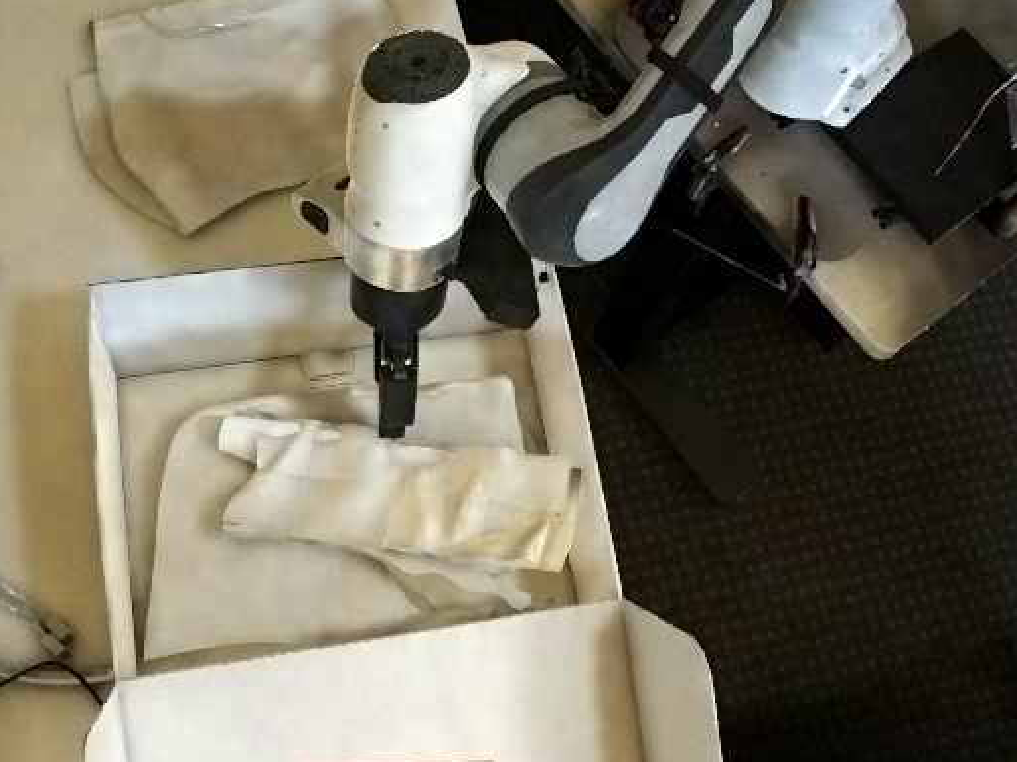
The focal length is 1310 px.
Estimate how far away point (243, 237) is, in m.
1.263
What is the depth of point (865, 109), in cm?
153.0
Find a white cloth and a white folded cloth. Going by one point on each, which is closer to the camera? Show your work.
White cloth: at (510, 516), depth ≈ 106.4 cm
White folded cloth: at (243, 54), depth ≈ 132.3 cm
Depths: 106.4 < 132.3
Closer: white cloth
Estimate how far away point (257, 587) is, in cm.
107.7
